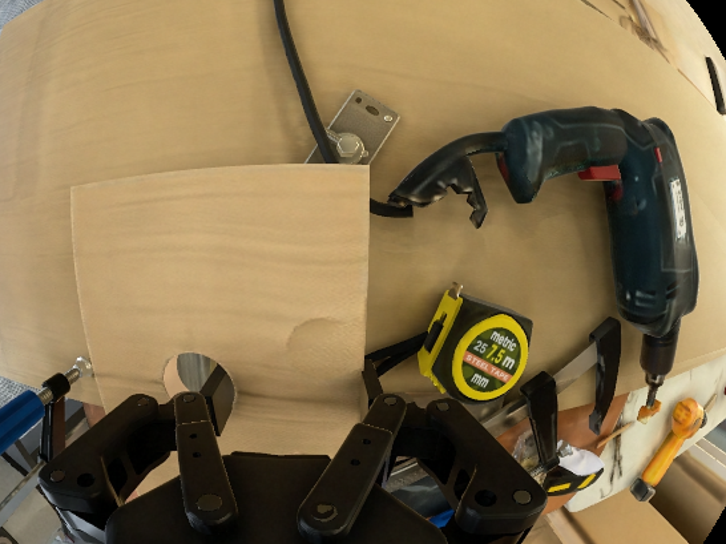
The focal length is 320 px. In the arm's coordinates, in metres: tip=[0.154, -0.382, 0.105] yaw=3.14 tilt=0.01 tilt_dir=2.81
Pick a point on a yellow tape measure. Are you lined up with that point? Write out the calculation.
Yellow tape measure: at (485, 350)
Spot straight below the gripper: (302, 334)
Offset right in the picture ≈ 0.109 m
Offset up in the picture ≈ 0.005 m (as if seen from straight overhead; perspective puts the point's pixel below the landing spot)
Picture right, in the arm's axes = (cos(yaw), sin(yaw)) = (cos(3.14), sin(3.14)) = (-1.000, 0.002)
Picture up, in the arm's axes = (-sin(yaw), cos(yaw)) = (-0.002, -1.000)
Move = offset right · picture right + offset up · picture up = 0.109 · (-1.000, 0.002) + 0.005 · (-0.002, -1.000) = (-0.109, -0.005) m
New position = tip + move = (0.154, -0.382) + (-0.109, -0.005) = (0.045, -0.387) m
Distance to move = √((-0.109)² + (-0.005)²) = 0.109 m
Lined up (within 0.02 m)? 0.109 ≥ 0.02, so no
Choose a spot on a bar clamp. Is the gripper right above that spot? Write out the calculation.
Bar clamp: at (544, 389)
Spot straight below the gripper: (302, 334)
Offset right in the picture ≈ 0.194 m
Offset up in the picture ≈ -0.050 m
Picture right, in the arm's axes = (cos(yaw), sin(yaw)) = (cos(3.14), sin(3.14)) = (-1.000, 0.002)
Picture up, in the arm's axes = (-sin(yaw), cos(yaw)) = (-0.002, -1.000)
Move = offset right · picture right + offset up · picture up = 0.194 · (-1.000, 0.002) + (-0.050) · (-0.002, -1.000) = (-0.194, 0.050) m
New position = tip + move = (0.154, -0.382) + (-0.194, 0.050) = (-0.040, -0.332) m
Distance to move = √((-0.194)² + 0.050²) = 0.200 m
Lined up (within 0.02 m)? 0.200 ≥ 0.02, so no
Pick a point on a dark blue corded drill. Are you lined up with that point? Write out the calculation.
Dark blue corded drill: at (636, 233)
Spot straight below the gripper: (302, 334)
Offset right in the picture ≈ 0.251 m
Offset up in the picture ≈ 0.081 m
Picture right, in the arm's axes = (cos(yaw), sin(yaw)) = (cos(3.14), sin(3.14)) = (-1.000, 0.002)
Picture up, in the arm's axes = (-sin(yaw), cos(yaw)) = (-0.002, -1.000)
Move = offset right · picture right + offset up · picture up = 0.251 · (-1.000, 0.002) + 0.081 · (-0.002, -1.000) = (-0.251, -0.080) m
New position = tip + move = (0.154, -0.382) + (-0.251, -0.080) = (-0.097, -0.462) m
Distance to move = √((-0.251)² + (-0.080)²) = 0.263 m
Lined up (within 0.02 m)? 0.263 ≥ 0.02, so no
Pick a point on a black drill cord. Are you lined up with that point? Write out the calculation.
Black drill cord: at (285, 29)
Spot straight below the gripper: (302, 334)
Offset right in the picture ≈ -0.008 m
Offset up in the picture ≈ 0.205 m
Picture right, in the arm's axes = (cos(yaw), sin(yaw)) = (cos(3.14), sin(3.14)) = (-1.000, 0.002)
Picture up, in the arm's axes = (-sin(yaw), cos(yaw)) = (-0.002, -1.000)
Move = offset right · picture right + offset up · picture up = -0.008 · (-1.000, 0.002) + 0.205 · (-0.002, -1.000) = (0.008, -0.205) m
New position = tip + move = (0.154, -0.382) + (0.008, -0.205) = (0.162, -0.587) m
Distance to move = √(0.008² + (-0.205)²) = 0.205 m
Lined up (within 0.02 m)? 0.205 ≥ 0.02, so no
